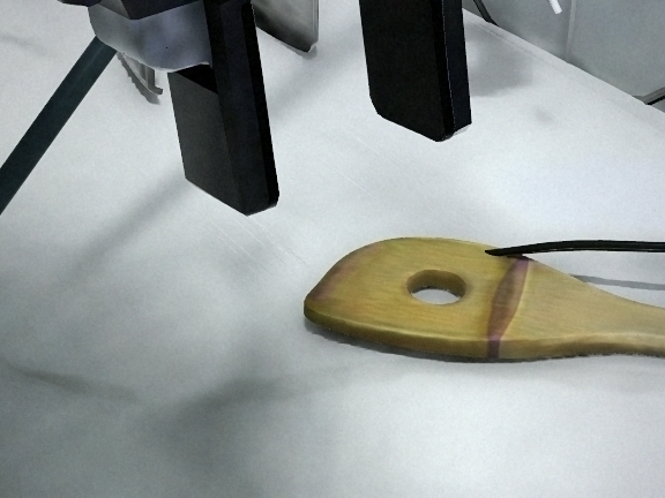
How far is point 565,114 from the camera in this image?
3.062 ft

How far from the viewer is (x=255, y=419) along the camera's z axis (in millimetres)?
783

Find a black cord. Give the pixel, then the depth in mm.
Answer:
(576,243), 826 mm

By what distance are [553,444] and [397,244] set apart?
0.356 ft

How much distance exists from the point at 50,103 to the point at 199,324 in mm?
124

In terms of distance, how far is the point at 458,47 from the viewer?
379 millimetres

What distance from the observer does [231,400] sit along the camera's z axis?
2.592 ft

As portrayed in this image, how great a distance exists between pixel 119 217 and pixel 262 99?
0.515 meters

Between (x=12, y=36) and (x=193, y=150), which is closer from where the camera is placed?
(x=193, y=150)

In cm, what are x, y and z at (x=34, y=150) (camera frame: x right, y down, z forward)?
(-9.4, -3.1, 72.6)

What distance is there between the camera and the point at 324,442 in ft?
2.542

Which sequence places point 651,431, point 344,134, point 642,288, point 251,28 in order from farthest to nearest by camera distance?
point 344,134, point 642,288, point 651,431, point 251,28

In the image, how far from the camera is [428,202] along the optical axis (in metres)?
0.884

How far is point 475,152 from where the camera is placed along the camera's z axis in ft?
2.987

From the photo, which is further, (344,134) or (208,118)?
(344,134)

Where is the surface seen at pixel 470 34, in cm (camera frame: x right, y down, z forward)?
(5.8, -9.1, 98.0)

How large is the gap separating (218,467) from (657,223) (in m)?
0.213

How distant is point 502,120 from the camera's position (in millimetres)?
929
